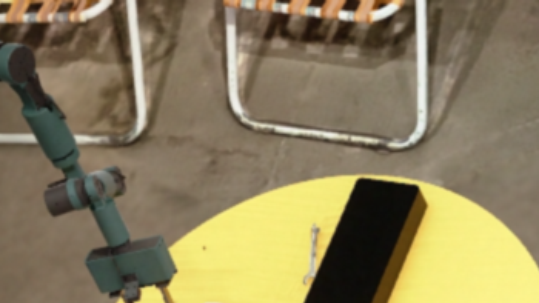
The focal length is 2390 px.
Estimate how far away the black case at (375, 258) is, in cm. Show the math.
Actual span ≈ 14.6 cm
Opposite edges: (330, 239), (401, 269)
Span in the image = √((401 − 330)² + (269 − 239)²) = 77 px
Depth = focal length × actual span / span in the image = 2390 × 14.6 / 77 = 453.2 cm
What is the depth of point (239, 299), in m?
4.563
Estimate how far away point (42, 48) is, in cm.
621.9
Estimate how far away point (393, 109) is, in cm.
571.5
